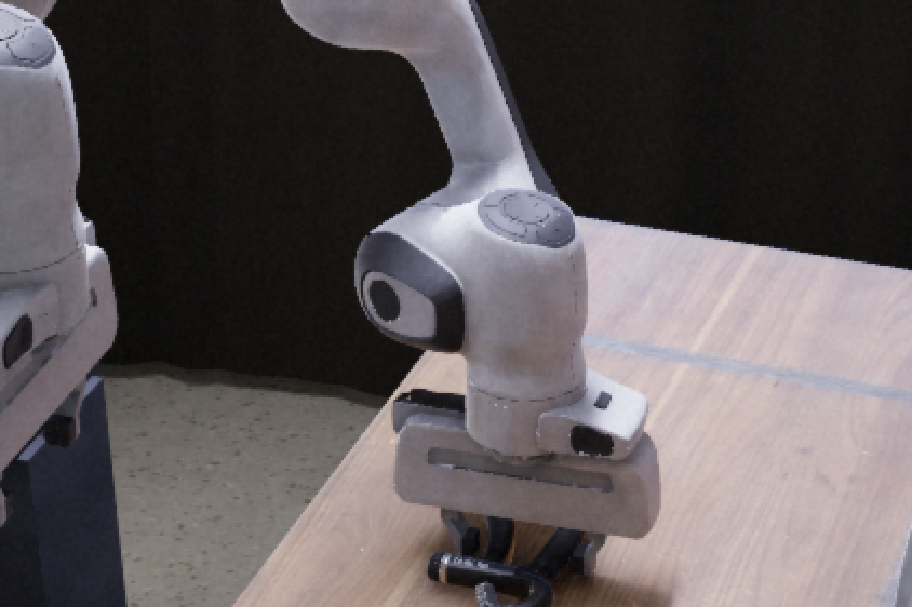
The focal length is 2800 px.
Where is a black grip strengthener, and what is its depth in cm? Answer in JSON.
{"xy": [502, 541], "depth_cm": 212.5}
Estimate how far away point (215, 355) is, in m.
4.031
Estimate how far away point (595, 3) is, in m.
3.593
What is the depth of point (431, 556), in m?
2.109
